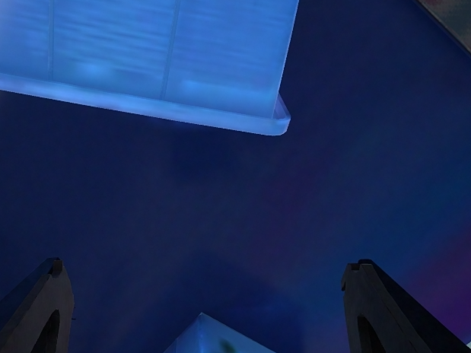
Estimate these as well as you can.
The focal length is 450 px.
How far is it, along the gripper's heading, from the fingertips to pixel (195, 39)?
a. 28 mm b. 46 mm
a
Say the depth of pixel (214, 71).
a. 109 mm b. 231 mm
a
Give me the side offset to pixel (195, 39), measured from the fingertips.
3 mm left.
